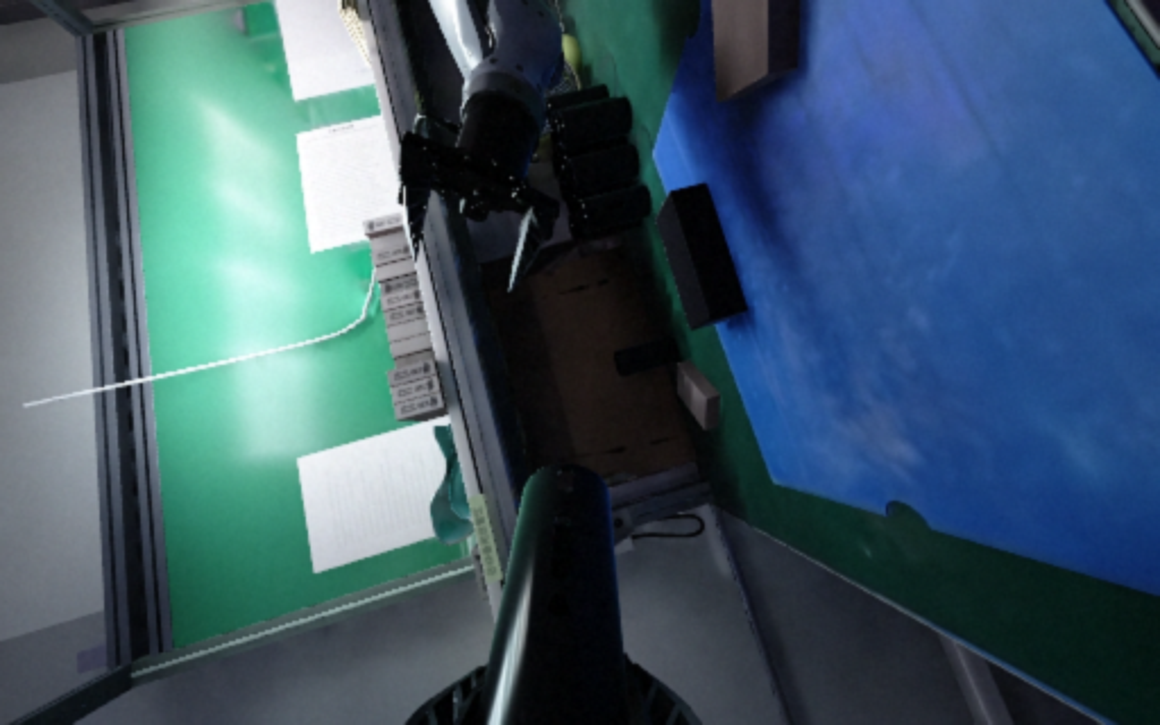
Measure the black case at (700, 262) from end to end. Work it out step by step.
Real size ~ 16.1 cm
Edge pixels: (677, 188), (720, 323)
Apparent size = sqrt((720 - 677)**2 + (323 - 188)**2) = 142 px
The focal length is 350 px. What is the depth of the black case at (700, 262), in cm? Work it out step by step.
Depth = focal length * real size / apparent size = 350 * 16.1 / 142 = 39.7 cm
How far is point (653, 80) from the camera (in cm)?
45.7
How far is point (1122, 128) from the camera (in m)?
0.13
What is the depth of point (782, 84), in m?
0.26
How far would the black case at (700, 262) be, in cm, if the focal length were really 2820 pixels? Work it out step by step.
Depth = focal length * real size / apparent size = 2820 * 16.1 / 142 = 319.7 cm
